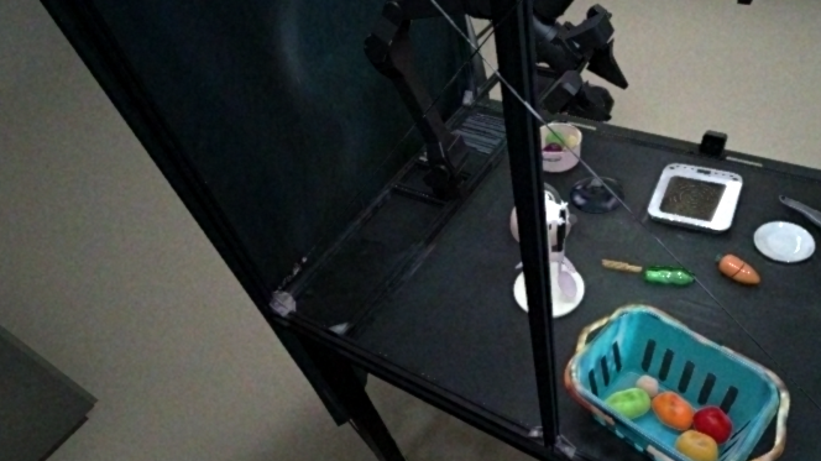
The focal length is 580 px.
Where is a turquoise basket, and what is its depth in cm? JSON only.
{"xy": [707, 354], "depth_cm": 80.7}
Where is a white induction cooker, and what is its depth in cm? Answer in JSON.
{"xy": [714, 203], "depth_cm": 110.4}
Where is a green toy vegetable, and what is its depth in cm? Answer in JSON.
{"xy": [663, 276], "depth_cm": 102.8}
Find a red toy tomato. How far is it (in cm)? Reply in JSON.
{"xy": [710, 418], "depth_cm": 81.0}
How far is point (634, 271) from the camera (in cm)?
106.4
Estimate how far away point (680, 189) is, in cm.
114.1
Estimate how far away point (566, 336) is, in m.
0.993
